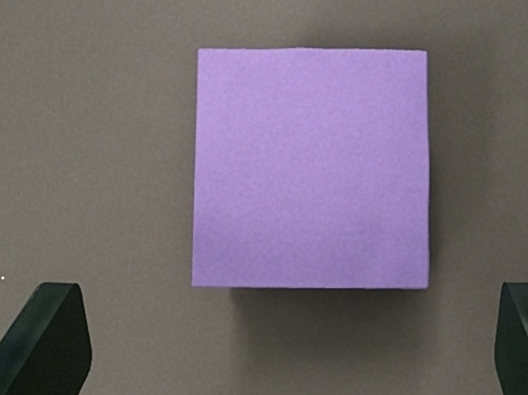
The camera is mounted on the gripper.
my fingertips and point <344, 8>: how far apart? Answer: 12.6 cm.
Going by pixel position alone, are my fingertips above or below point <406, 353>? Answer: Above.
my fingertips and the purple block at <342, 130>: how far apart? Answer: 4.7 cm.
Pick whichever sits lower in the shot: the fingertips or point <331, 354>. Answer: Point <331, 354>.
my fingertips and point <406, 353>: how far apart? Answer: 8.7 cm.
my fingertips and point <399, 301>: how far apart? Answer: 8.4 cm.
